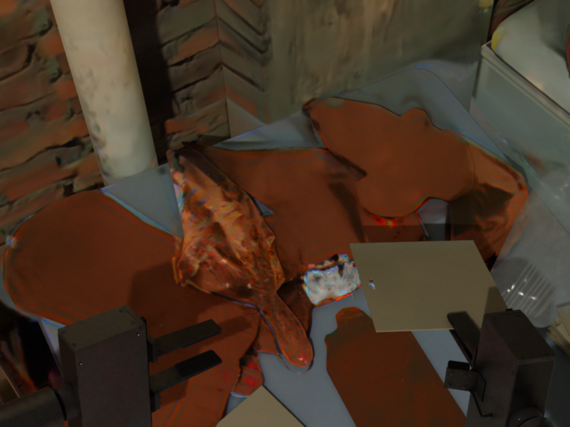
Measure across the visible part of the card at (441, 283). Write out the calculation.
Physical size: about 17.0 cm
Edge pixels: (362, 287), (494, 282)
Apparent size = sqrt((494 - 362)^2 + (287 - 282)^2) = 132 px
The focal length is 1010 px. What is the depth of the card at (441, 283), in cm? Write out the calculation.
Distance = focal length * physical size / apparent size = 1010 * 17.0 / 132 = 130.1 cm
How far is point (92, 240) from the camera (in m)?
1.576
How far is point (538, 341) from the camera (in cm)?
103.5
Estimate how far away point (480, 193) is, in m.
1.604
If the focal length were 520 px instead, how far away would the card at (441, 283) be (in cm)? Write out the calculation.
Distance = focal length * physical size / apparent size = 520 * 17.0 / 132 = 67.0 cm
